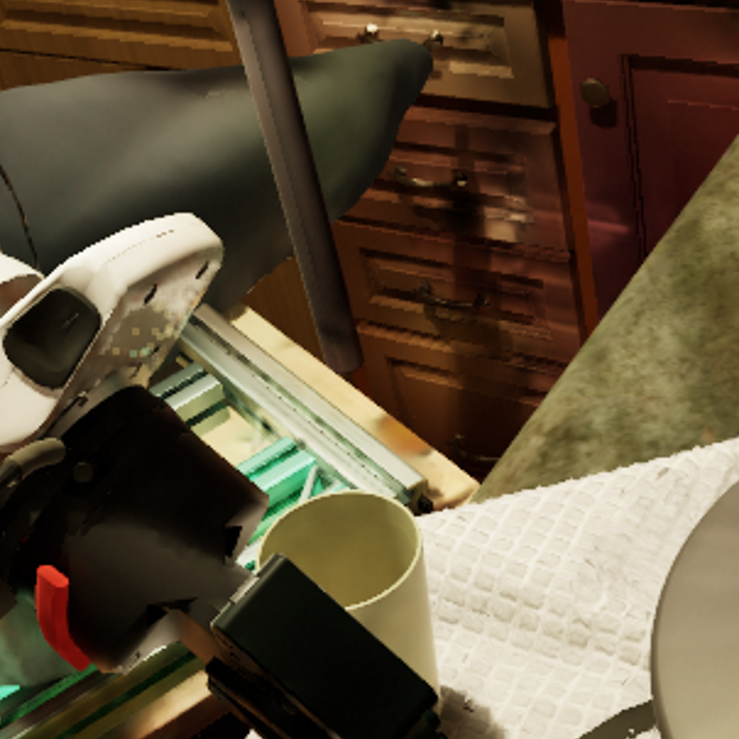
Tell me if pixel 605,534 is farther away than pixel 67,91. Reply YES or NO.
Answer:
NO
Is pixel 343,250 more remote from the camera than pixel 99,654? Reply YES or NO.
Answer:
YES
Report the point-to-point distance between pixel 292,583 and pixel 174,45. Roughly is fine.
Answer:
About 1.5 metres
Tell me if pixel 703,155 is farther away than pixel 174,45. Reply YES or NO.
Answer:
NO
Tell me the distance between pixel 67,91 and pixel 605,534. Roughly is fine.
Answer:
About 0.6 metres
How far away does pixel 292,583 sit from the point where this was shot? Roughly is fine.
Answer:
About 0.4 metres
If you stretched a string from pixel 703,155 straight to pixel 99,654, how long would it be? Roughly is fine.
Answer:
About 1.2 metres
